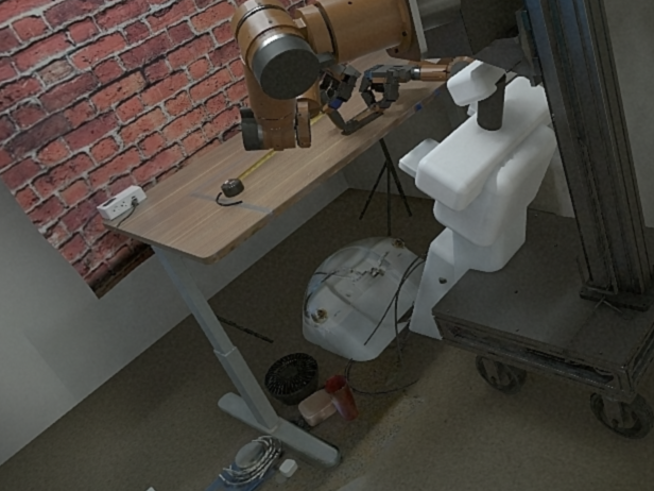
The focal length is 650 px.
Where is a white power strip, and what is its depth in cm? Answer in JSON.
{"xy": [116, 202], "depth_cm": 211.9}
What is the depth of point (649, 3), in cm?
208.0
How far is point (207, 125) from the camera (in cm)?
240.3
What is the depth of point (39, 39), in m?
1.98
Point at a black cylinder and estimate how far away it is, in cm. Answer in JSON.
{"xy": [299, 375], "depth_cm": 243.3}
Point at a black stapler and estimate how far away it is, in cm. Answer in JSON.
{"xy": [349, 124], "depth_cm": 205.6}
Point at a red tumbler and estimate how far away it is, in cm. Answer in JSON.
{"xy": [343, 392], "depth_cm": 216.0}
